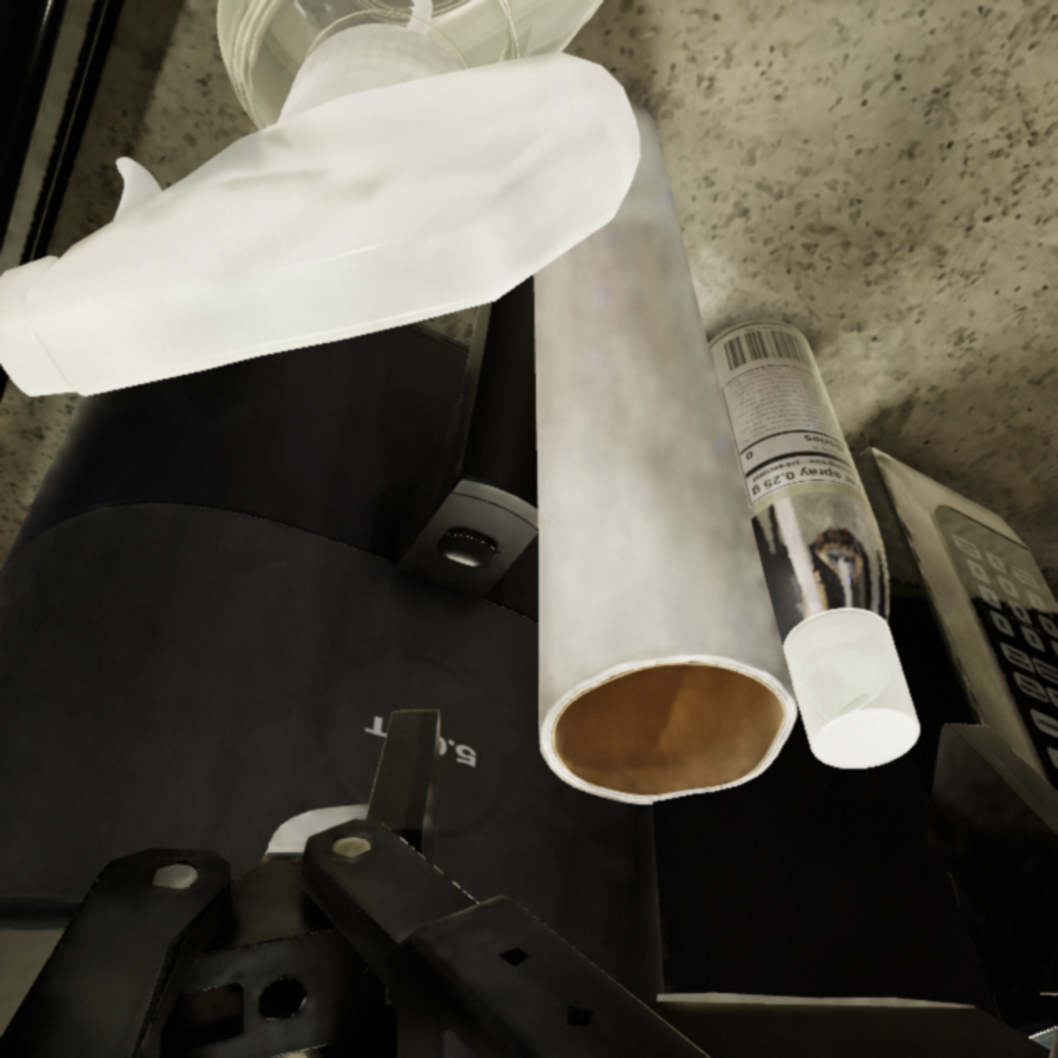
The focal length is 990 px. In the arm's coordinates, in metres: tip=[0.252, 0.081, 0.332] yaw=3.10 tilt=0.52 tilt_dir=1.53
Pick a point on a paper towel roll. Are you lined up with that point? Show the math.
Paper towel roll: pixel (646, 423)
Going straight down, the gripper lands at: (590, 106)
Gap right in the picture ~ 0.001 m
Gap up in the picture ~ 0.009 m, after correcting for the viewing angle (in raw pixels, the point is below the landing spot)
Picture right, in the arm's axes = (cos(yaw), sin(yaw)) = (cos(3.10), sin(3.10)) = (-0.999, 0.042)
Picture up, in the arm's axes = (-sin(yaw), cos(yaw)) = (-0.042, -0.999)
Move = gap right * picture right + gap up * picture up = 0.001 * (-0.999, 0.042) + 0.009 * (-0.042, -0.999) = (-0.001, -0.009) m
Target = tip + move = (0.252, 0.081) + (-0.001, -0.009) = (0.251, 0.072) m
Distance to move = sqrt((-0.001)**2 + (-0.009)**2) = 0.009 m
Lined up (within 0.02 m)? 0.009 < 0.02, so yes
